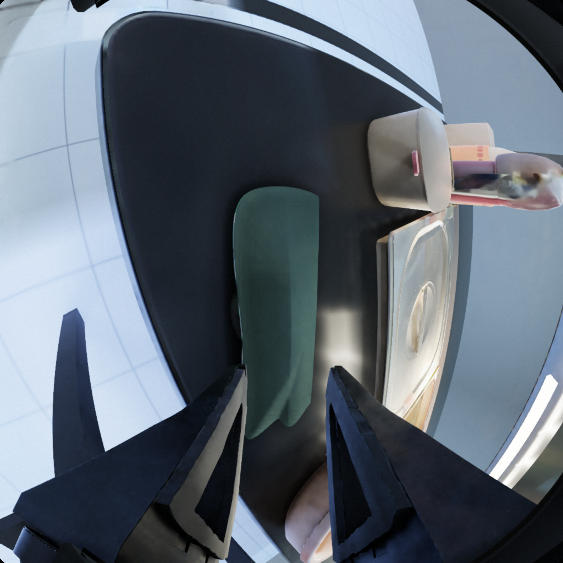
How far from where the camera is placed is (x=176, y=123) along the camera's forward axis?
0.12m

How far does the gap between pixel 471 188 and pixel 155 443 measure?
1.225ft

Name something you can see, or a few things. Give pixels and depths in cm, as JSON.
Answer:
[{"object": "beige lidded container", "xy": [398, 143], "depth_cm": 20.9}, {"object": "green cloth", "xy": [268, 249], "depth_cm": 17.1}, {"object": "steel tray lid", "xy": [417, 328], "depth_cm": 41.2}]

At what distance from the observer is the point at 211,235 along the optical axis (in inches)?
6.05

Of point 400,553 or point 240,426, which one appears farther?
point 240,426

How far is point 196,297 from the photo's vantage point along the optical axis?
0.506 ft

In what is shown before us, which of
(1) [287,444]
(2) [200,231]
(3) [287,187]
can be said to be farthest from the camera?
(1) [287,444]

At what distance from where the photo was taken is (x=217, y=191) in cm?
15.1

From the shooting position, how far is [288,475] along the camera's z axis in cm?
25.4

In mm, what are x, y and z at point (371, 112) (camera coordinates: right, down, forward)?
(95, -178, 239)

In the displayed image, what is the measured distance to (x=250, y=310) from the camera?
17.0 centimetres

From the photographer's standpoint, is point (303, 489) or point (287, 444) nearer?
point (287, 444)

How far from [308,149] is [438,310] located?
1.361 ft

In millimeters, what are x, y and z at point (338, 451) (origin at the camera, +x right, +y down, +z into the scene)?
(18, 54, 74)

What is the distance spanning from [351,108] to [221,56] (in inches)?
5.41

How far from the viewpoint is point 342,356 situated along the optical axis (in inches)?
10.65

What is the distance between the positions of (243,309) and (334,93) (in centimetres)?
20.0

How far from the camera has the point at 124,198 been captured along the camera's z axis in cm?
11.7
